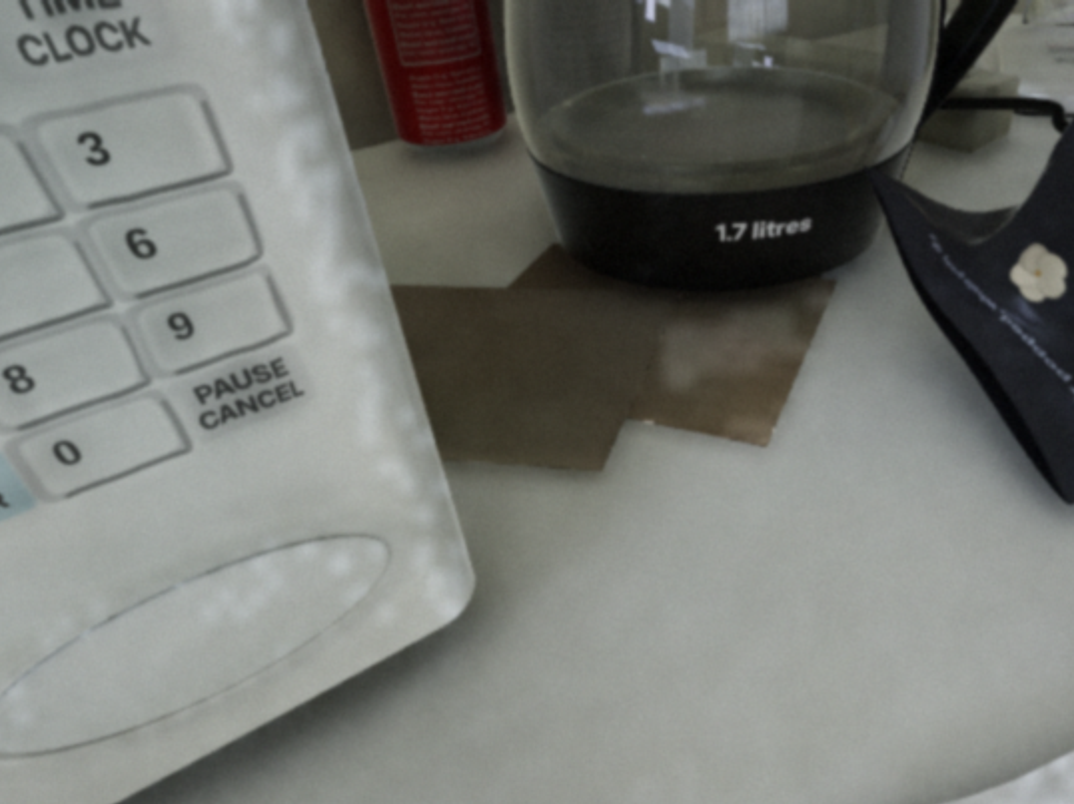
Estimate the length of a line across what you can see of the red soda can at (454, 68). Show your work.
Physical size ≈ 6.4 cm
Endpoints: (383, 80), (498, 61)
Apparent size = √((498 - 383)² + (80 - 61)²) = 117 px
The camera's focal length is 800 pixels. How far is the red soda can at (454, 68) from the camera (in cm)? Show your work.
Distance from the camera = focal length · physical size / apparent size = 800 · 6.4 / 117 = 43.8 cm
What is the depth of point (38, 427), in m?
0.106
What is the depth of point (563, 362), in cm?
27.6
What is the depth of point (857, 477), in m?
0.224
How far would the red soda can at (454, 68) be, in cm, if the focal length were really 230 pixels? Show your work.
Distance from the camera = focal length · physical size / apparent size = 230 · 6.4 / 117 = 12.6 cm
